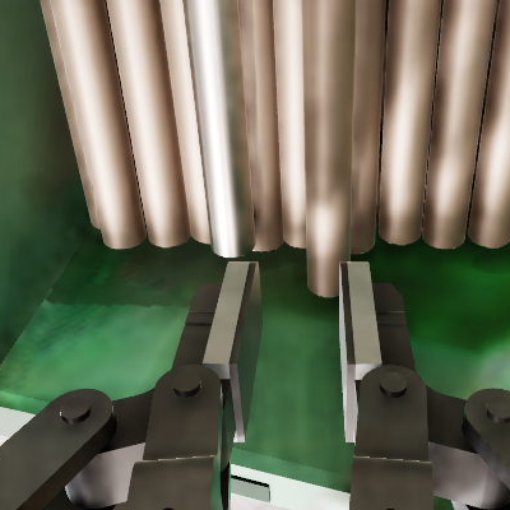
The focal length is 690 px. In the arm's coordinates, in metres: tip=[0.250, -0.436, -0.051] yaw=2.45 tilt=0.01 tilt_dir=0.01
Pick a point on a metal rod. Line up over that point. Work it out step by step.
Metal rod: pixel (321, 72)
Going straight down, the gripper lands at: (305, 221)
Error right in the picture ≈ 0.006 m
Error up in the picture ≈ 0.046 m
Picture right, in the arm's axes = (cos(yaw), sin(yaw)) = (cos(2.45), sin(2.45)) = (-0.770, 0.638)
Picture up, in the arm's axes = (-sin(yaw), cos(yaw)) = (-0.638, -0.770)
Move = error right * picture right + error up * picture up = 0.006 * (-0.770, 0.638) + 0.046 * (-0.638, -0.770) = (-0.034, -0.032) m
New position = tip + move = (0.250, -0.436) + (-0.034, -0.032) = (0.216, -0.468) m
Length of the move = sqrt((-0.034)^2 + (-0.032)^2) = 0.047 m
Lined up to begin with (within 0.02 m)? 0.047 >= 0.02, so no
